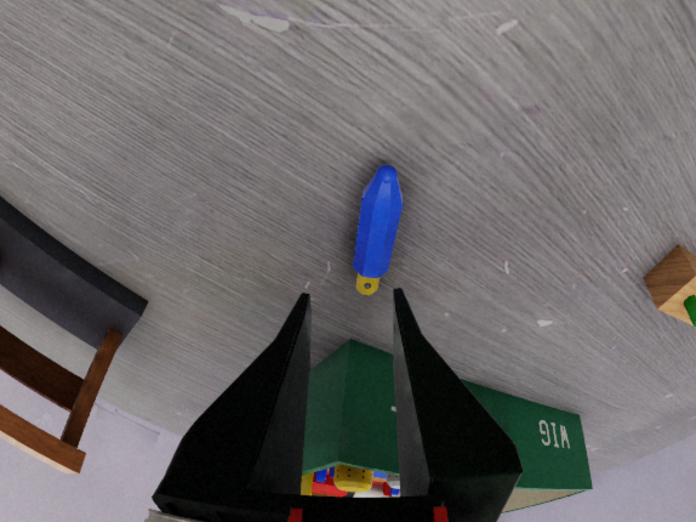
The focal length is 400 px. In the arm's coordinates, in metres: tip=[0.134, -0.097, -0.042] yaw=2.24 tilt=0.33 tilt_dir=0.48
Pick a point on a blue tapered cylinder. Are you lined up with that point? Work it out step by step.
Blue tapered cylinder: at (374, 227)
Going straight down, the gripper lands at: (362, 243)
Gap right in the picture ≈ 0.005 m
Gap up in the picture ≈ 0.011 m
Picture right, in the arm's axes = (cos(yaw), sin(yaw)) = (cos(2.24), sin(2.24)) = (-0.620, 0.784)
Picture up, in the arm's axes = (-sin(yaw), cos(yaw)) = (-0.784, -0.620)
Move = gap right * picture right + gap up * picture up = 0.005 * (-0.620, 0.784) + 0.011 * (-0.784, -0.620) = (-0.012, -0.003) m
Target = tip + move = (0.134, -0.097) + (-0.012, -0.003) = (0.122, -0.100) m
Distance to move = sqrt((-0.012)^2 + (-0.003)^2) = 0.012 m
Lined up (within 0.02 m)? 0.012 < 0.02, so yes
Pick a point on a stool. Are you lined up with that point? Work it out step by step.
Stool: at (118, 307)
Going straight down, the gripper lands at: (362, 243)
Gap right in the picture ≈ -0.172 m
Gap up in the picture ≈ -0.073 m
Picture right, in the arm's axes = (cos(yaw), sin(yaw)) = (cos(2.24), sin(2.24)) = (-0.620, 0.784)
Picture up, in the arm's axes = (-sin(yaw), cos(yaw)) = (-0.784, -0.620)
Move = gap right * picture right + gap up * picture up = -0.172 * (-0.620, 0.784) + (-0.073) * (-0.784, -0.620) = (0.164, -0.090) m
Target = tip + move = (0.134, -0.097) + (0.164, -0.090) = (0.298, -0.187) m
Distance to move = sqrt(0.164^2 + (-0.090)^2) = 0.187 m
Lined up (within 0.02 m)? 0.187 >= 0.02, so no
